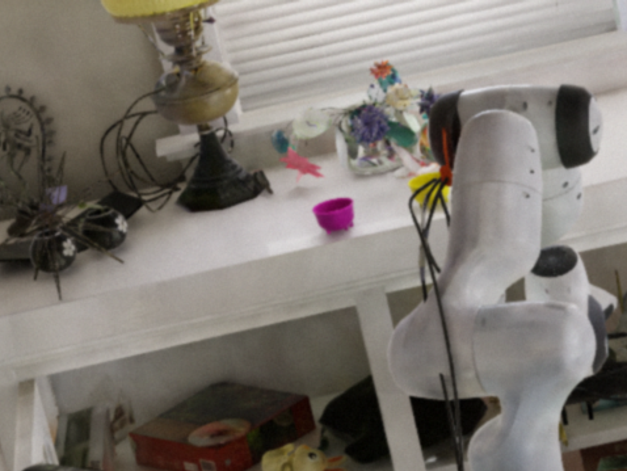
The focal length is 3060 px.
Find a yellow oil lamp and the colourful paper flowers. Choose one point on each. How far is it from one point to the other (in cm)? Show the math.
Yellow oil lamp: pixel (203, 95), depth ≈ 445.9 cm
Colourful paper flowers: pixel (382, 146), depth ≈ 449.4 cm
Gap in the image plane ≈ 27.0 cm
Depth gap = 449.4 - 445.9 = 3.5 cm
Distance = √(gap in the image plane² + depth gap²) = √(27.0² + 3.5²) = 27.2 cm
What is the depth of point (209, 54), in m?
4.62
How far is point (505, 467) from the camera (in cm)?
365.6
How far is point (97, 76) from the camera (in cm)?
464.3
